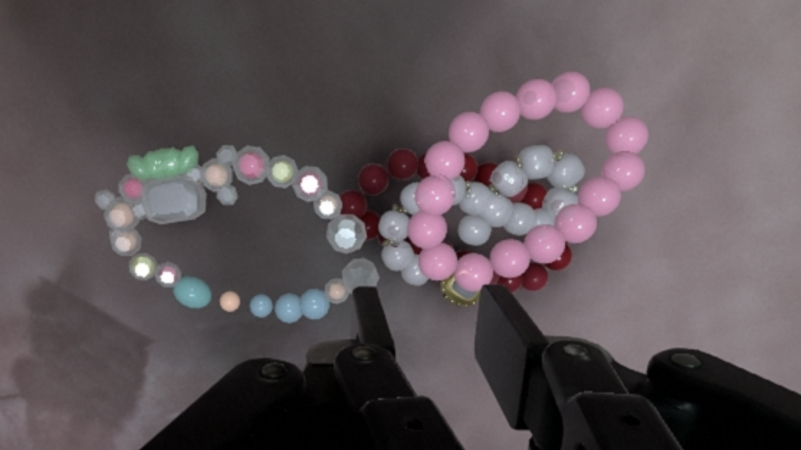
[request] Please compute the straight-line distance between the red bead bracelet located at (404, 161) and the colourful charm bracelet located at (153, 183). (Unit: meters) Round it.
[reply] 0.08 meters
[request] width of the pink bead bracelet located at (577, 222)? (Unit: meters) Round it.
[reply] It's about 0.05 meters across.
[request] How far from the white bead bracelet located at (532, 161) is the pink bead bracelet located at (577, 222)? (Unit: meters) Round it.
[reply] It's about 0.02 meters.
